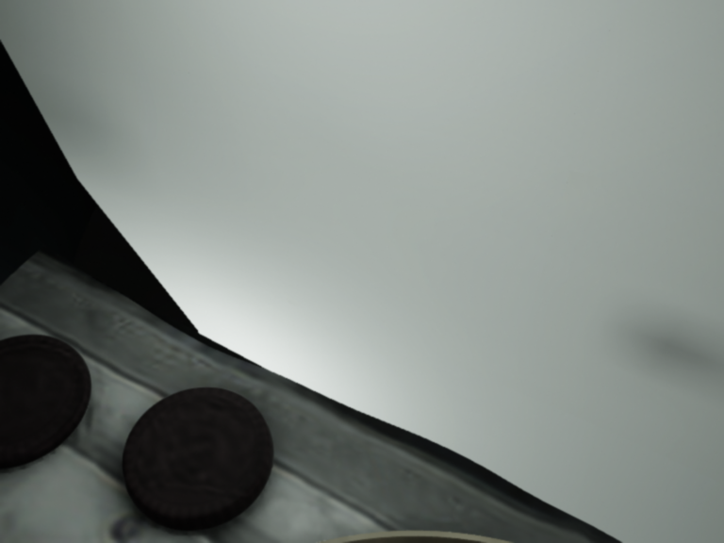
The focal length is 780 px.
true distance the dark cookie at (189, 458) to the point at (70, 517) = 3.9cm
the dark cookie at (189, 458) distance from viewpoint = 22.6cm
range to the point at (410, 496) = 22.7cm
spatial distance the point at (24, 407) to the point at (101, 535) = 4.8cm
